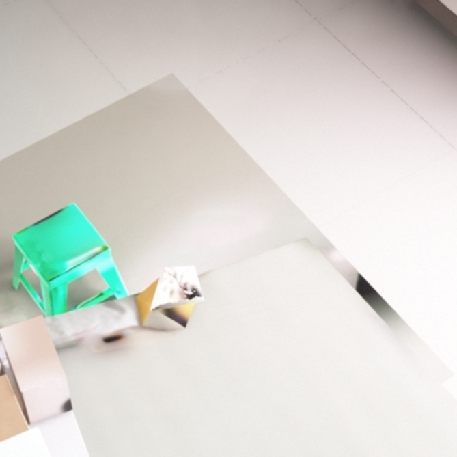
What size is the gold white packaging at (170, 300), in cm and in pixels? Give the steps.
Actual size ≈ 17.1 cm
Opposite edges: (163, 268), (176, 329)
Size in the image = √((176 − 163)² + (329 − 268)²) = 62 px
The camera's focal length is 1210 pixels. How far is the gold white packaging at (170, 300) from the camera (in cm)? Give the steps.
Depth = focal length × actual size / size in the image = 1210 × 17.1 / 62 = 333.7 cm
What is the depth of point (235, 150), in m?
4.312
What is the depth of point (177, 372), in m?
3.207
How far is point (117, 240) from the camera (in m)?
4.098
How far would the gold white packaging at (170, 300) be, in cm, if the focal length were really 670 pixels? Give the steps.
Depth = focal length × actual size / size in the image = 670 × 17.1 / 62 = 184.8 cm
